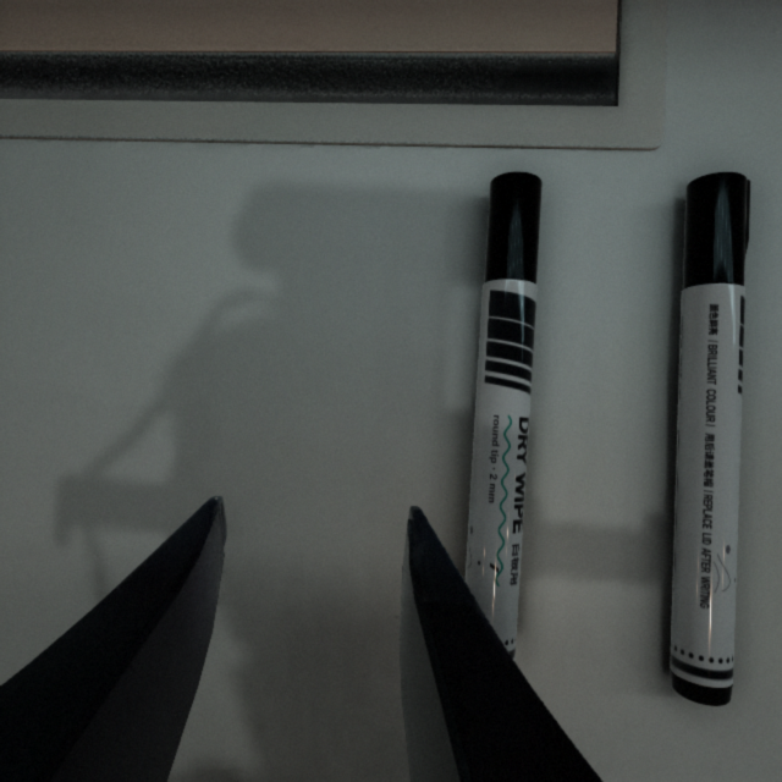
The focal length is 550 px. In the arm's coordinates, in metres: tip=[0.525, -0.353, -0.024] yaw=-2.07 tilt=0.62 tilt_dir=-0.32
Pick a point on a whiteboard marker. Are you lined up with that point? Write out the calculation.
Whiteboard marker: at (706, 576)
Where the gripper would land if lowered straight down: (358, 492)
Gap right in the image ~ 0.096 m
Gap up in the image ~ -0.014 m
Image right, in the arm's axes = (cos(yaw), sin(yaw)) = (cos(-2.07), sin(-2.07)) = (-0.479, -0.878)
Image up, in the arm's axes = (-sin(yaw), cos(yaw)) = (0.878, -0.479)
Move = gap right * image right + gap up * image up = 0.096 * (-0.479, -0.878) + (-0.014) * (0.878, -0.479) = (-0.058, -0.078) m
New position = tip + move = (0.525, -0.353) + (-0.058, -0.078) = (0.467, -0.431) m
Length of the move = sqrt((-0.058)**2 + (-0.078)**2) = 0.097 m
Lined up (within 0.02 m)? 0.097 >= 0.02, so no
